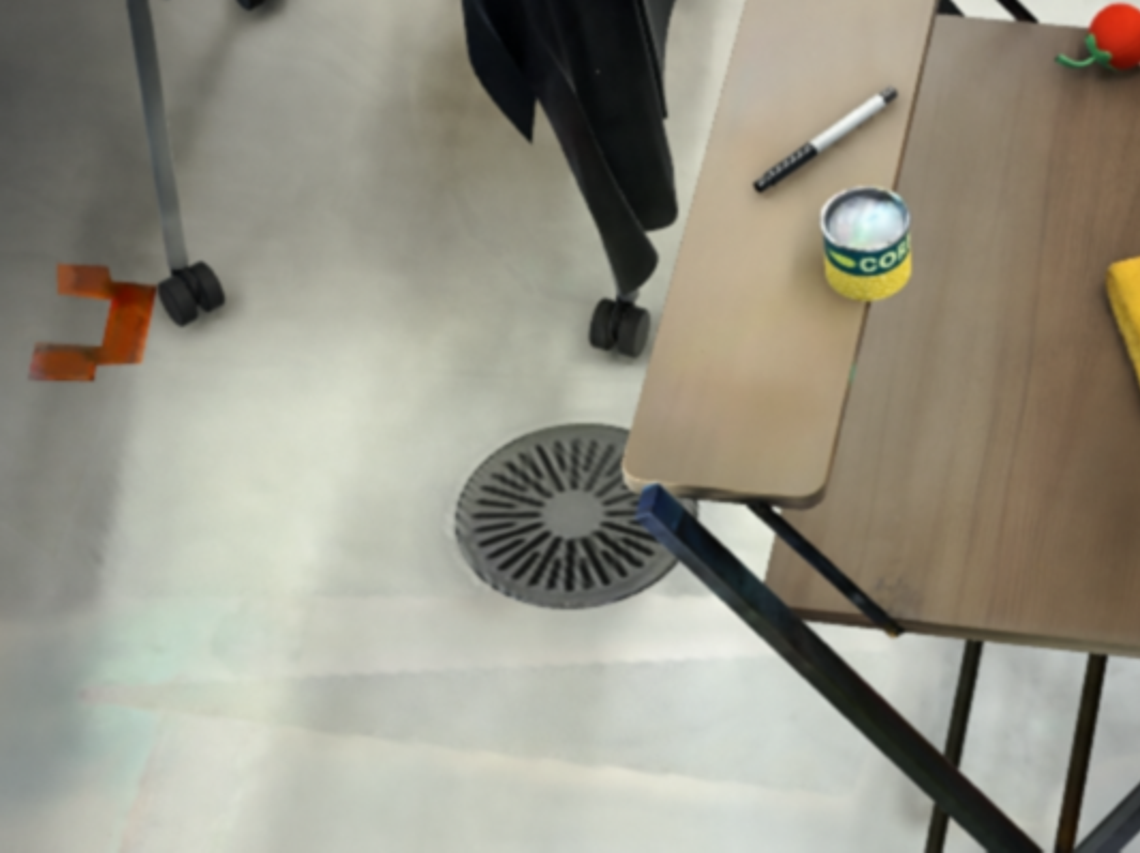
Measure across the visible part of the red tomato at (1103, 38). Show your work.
True size ≈ 4.8 cm
Opposite edges: (1102, 65), (1105, 6)
Size in the image = √((1105 − 1102)² + (65 − 6)²) = 59 px
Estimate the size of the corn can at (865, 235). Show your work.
True size ≈ 8.5 cm
Opposite edges: (865, 185), (865, 300)
Size in the image = 300 − 185 = 115 px
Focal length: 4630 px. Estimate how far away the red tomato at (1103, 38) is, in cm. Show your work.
Distance = focal length × true size / size in the image = 4630 × 4.8 / 59 = 376.7 cm
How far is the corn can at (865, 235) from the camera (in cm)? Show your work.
Distance = focal length × true size / size in the image = 4630 × 8.5 / 115 = 342.2 cm
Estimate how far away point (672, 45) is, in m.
4.800
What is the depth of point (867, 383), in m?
3.521
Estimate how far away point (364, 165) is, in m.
4.712
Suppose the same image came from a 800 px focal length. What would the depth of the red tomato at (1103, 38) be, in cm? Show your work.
Distance = focal length × true size / size in the image = 800 × 4.8 / 59 = 65.1 cm
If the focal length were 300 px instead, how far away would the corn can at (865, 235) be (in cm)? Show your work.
Distance = focal length × true size / size in the image = 300 × 8.5 / 115 = 22.2 cm
